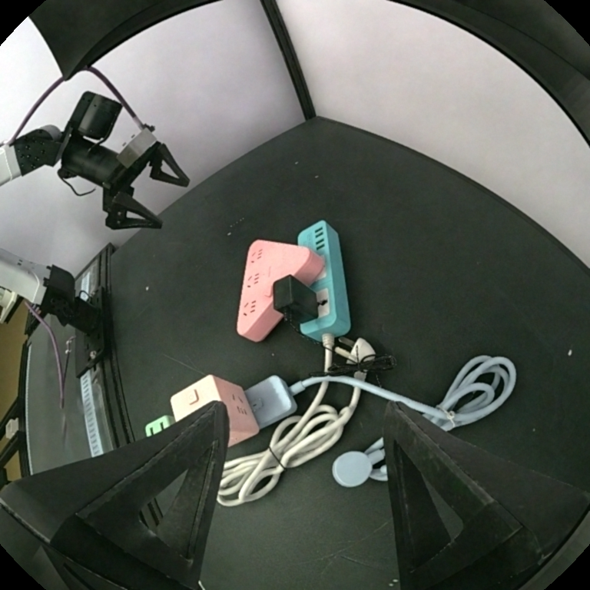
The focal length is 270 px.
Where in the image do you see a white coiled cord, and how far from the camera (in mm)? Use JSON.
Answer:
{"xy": [316, 399], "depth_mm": 266}

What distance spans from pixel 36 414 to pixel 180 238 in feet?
2.073

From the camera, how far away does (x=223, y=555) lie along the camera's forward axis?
0.670 ft

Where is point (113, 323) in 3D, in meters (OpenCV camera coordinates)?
(-0.380, 0.059, 0.465)

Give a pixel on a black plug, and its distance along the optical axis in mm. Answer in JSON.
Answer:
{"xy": [286, 298], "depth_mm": 265}

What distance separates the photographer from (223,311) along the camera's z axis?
15.28 inches

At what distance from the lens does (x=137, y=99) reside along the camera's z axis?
0.448 m

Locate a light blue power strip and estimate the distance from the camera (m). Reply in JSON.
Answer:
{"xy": [276, 404], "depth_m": 0.267}

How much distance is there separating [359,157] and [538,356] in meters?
0.474

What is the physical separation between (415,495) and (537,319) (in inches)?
12.64

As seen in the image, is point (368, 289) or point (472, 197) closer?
point (368, 289)

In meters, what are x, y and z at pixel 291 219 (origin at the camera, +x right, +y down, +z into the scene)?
(-0.006, -0.130, 0.446)

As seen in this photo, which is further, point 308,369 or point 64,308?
point 64,308

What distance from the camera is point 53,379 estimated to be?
44.9 cm

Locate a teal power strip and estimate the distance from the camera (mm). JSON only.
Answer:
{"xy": [327, 324], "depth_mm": 281}

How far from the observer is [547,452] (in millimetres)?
161

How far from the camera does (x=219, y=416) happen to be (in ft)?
0.277

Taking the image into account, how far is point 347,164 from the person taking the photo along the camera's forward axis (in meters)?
0.487

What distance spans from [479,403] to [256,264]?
326 millimetres

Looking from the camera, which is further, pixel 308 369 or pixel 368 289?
pixel 368 289

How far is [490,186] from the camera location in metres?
0.375
